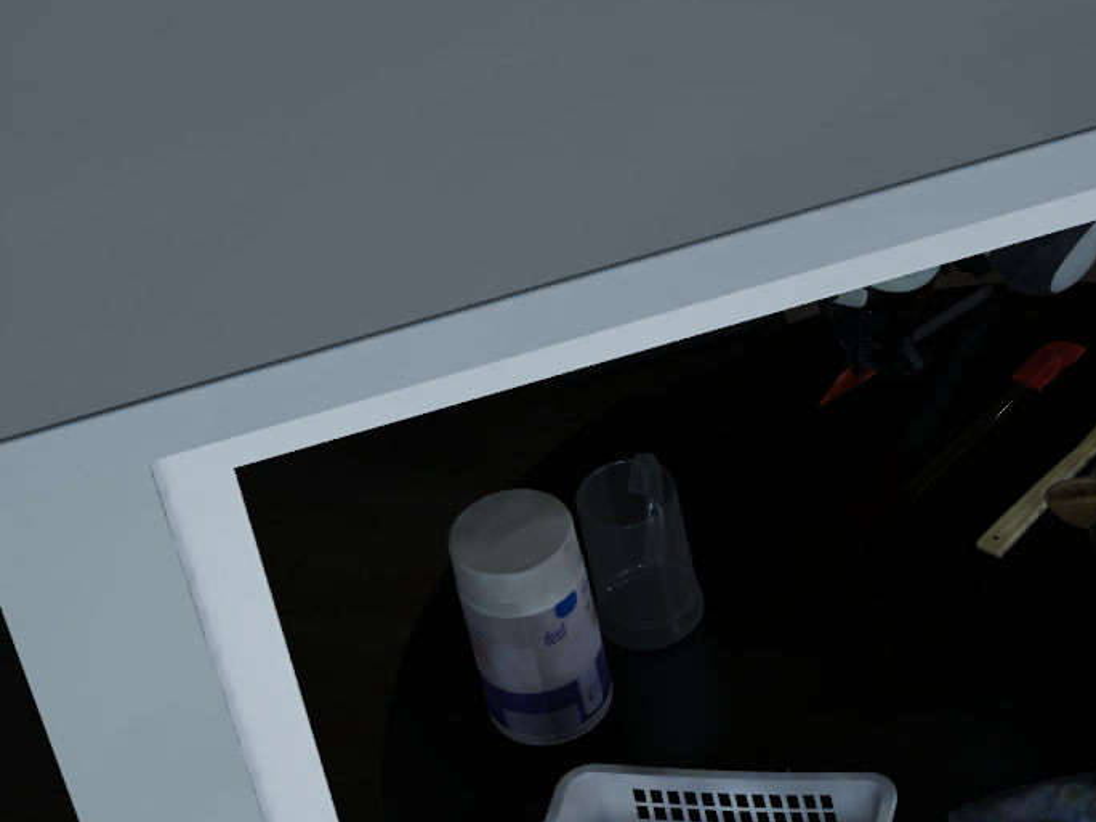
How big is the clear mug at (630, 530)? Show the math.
Real span: about 16.9 cm
Edges: (613, 461), (659, 647)
Span in pixels = sqrt((659 - 613)^2 + (647 - 461)^2) = 192 px
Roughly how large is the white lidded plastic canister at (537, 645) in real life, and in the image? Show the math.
Real span: about 22.9 cm
Edges: (499, 492), (562, 742)
Span in pixels = sqrt((562 - 499)^2 + (742 - 492)^2) = 258 px
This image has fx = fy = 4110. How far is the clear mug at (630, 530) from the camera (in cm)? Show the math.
Depth = focal length * real span / span in pixels = 4110 * 16.9 / 192 = 361.8 cm
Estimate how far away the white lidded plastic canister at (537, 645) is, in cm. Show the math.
Depth = focal length * real span / span in pixels = 4110 * 22.9 / 258 = 364.8 cm
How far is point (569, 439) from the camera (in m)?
3.82
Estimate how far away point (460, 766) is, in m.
3.53
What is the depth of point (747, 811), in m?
3.45
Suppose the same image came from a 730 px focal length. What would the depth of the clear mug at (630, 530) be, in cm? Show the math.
Depth = focal length * real span / span in pixels = 730 * 16.9 / 192 = 64.3 cm
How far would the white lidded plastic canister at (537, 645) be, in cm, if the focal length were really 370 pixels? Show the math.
Depth = focal length * real span / span in pixels = 370 * 22.9 / 258 = 32.8 cm
